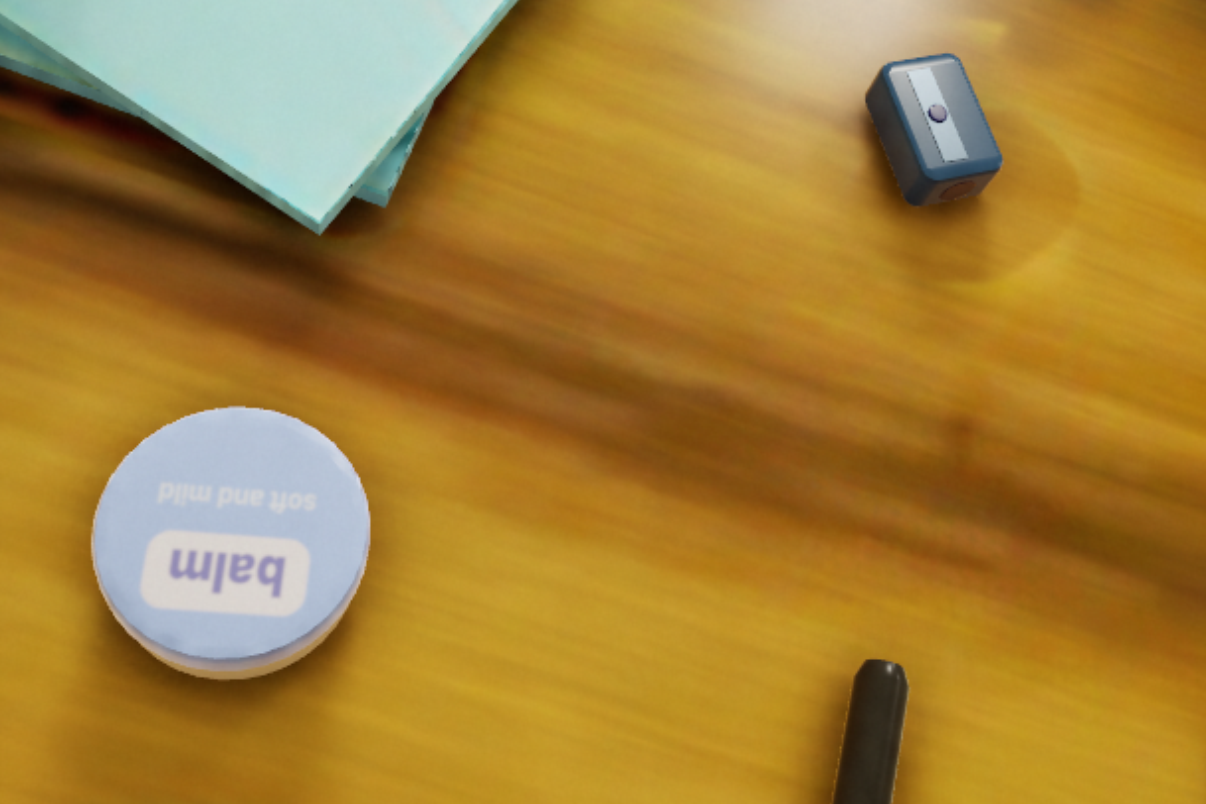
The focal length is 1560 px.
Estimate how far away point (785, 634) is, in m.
0.26
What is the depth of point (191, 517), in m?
0.22
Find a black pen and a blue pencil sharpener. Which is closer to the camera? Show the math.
Black pen: pixel (874, 702), depth ~ 24.6 cm
Blue pencil sharpener: pixel (929, 117), depth ~ 29.4 cm
Depths: 24.6 < 29.4
Closer to the camera: black pen
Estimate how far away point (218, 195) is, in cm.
26.5
